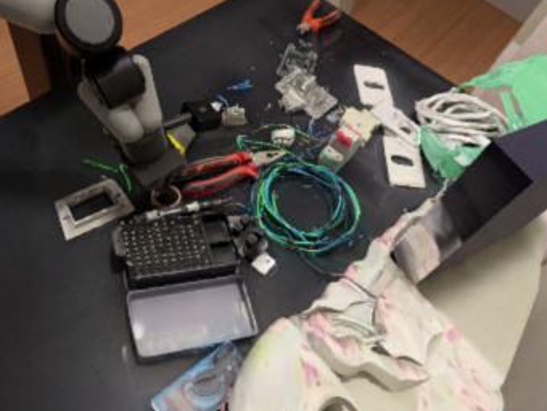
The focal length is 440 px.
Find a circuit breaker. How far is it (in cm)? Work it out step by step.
Location: (340, 153)
Opposite edges: (325, 170), (353, 129)
Span in pixels = sqrt((353 - 325)^2 + (170 - 129)^2) = 50 px
Real span: about 8.3 cm
Depth = focal length * real span / span in pixels = 440 * 8.3 / 50 = 73.0 cm
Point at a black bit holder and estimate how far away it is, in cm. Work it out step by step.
Location: (164, 247)
Opposite edges: (123, 257), (233, 239)
Span in pixels = sqrt((233 - 123)^2 + (257 - 239)^2) = 111 px
Real span: about 15.0 cm
Depth = focal length * real span / span in pixels = 440 * 15.0 / 111 = 59.5 cm
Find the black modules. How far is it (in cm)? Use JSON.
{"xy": [245, 242], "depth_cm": 64.4}
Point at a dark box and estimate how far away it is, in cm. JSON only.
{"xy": [514, 171], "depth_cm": 48.7}
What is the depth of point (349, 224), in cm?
73.7
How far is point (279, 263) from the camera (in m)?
0.670
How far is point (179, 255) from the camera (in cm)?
58.7
